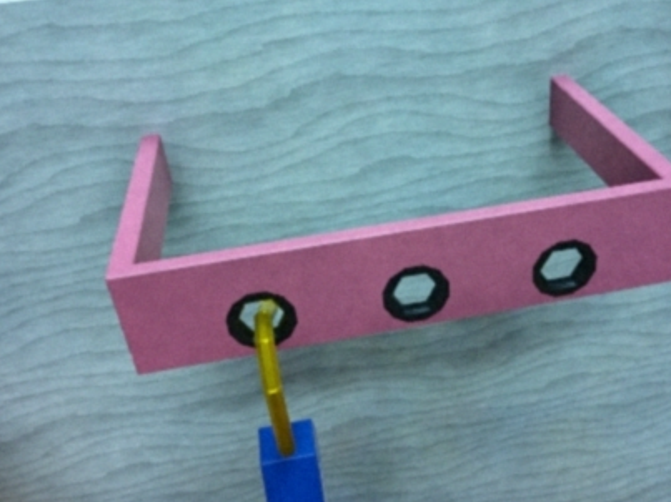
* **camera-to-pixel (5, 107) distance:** 15.6 centimetres
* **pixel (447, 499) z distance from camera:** 23.8 centimetres
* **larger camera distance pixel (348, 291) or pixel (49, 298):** pixel (49, 298)
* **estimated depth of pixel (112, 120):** 16.0 centimetres
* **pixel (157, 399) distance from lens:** 20.1 centimetres
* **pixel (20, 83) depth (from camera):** 15.4 centimetres
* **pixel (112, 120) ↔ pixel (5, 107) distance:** 2.1 centimetres
